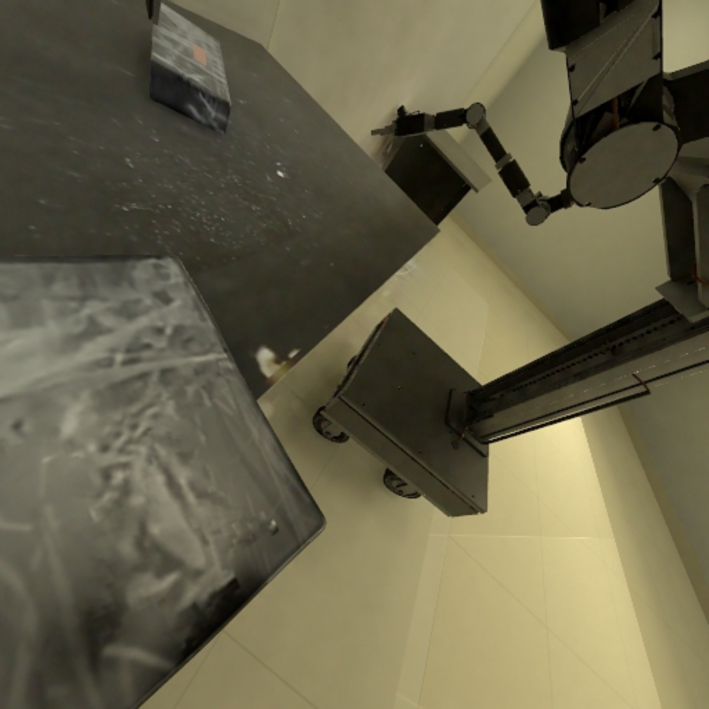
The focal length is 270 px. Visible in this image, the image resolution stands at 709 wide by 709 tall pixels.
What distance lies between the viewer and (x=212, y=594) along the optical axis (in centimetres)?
9.4

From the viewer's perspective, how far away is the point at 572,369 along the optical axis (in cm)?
69.7

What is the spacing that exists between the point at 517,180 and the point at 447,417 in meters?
0.763

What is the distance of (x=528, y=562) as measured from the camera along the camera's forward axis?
50.14 inches

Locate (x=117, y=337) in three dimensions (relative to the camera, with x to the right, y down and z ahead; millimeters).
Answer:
(-104, -8, 118)

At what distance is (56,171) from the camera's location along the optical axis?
196mm

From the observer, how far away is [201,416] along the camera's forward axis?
0.121 meters

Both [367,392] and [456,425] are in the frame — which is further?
[456,425]

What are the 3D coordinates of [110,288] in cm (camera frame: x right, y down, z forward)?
(-11.5, -3.1, 12.7)

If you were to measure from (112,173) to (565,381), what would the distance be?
2.773ft

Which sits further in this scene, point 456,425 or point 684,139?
point 456,425

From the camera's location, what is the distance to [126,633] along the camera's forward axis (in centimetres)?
8.0

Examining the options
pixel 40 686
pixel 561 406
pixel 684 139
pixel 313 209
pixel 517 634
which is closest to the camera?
pixel 40 686

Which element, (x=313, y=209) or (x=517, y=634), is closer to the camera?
(x=313, y=209)

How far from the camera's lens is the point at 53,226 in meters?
0.175

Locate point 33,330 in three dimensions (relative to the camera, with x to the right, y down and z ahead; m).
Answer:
(-0.124, -0.009, 0.104)

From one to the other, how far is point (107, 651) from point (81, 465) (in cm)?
5.4

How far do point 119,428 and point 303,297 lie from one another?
0.637 feet

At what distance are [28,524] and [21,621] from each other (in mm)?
24

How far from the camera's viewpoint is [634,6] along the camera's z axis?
140mm

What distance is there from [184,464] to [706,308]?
0.784m

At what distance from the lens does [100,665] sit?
7.5 centimetres

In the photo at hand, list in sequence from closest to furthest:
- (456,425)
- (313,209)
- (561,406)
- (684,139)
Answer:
(684,139) < (313,209) < (561,406) < (456,425)
